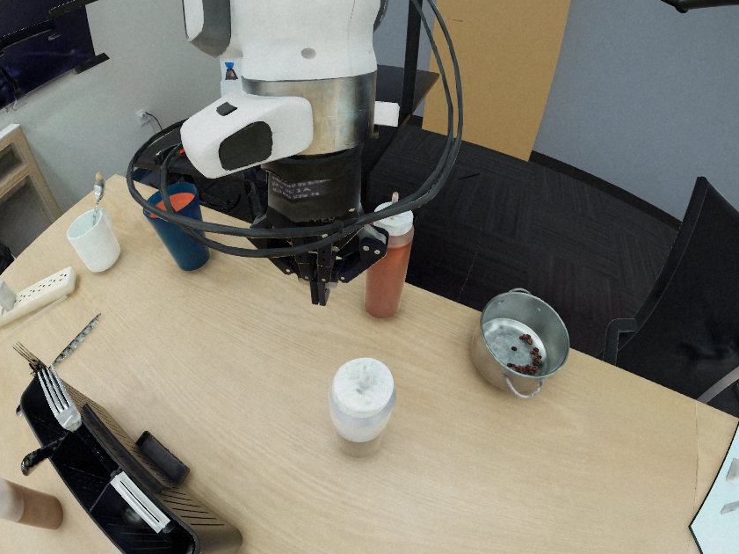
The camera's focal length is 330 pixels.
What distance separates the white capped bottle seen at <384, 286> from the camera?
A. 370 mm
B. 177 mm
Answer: A
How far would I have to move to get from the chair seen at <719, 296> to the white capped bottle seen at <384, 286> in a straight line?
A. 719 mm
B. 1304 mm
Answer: A
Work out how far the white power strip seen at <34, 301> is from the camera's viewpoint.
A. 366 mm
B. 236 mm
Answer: A
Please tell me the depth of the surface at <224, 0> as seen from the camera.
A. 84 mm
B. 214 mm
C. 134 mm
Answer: C
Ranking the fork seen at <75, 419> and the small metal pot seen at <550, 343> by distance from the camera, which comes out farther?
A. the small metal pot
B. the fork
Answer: A
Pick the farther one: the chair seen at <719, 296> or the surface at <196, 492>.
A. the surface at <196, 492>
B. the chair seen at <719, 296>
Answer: B
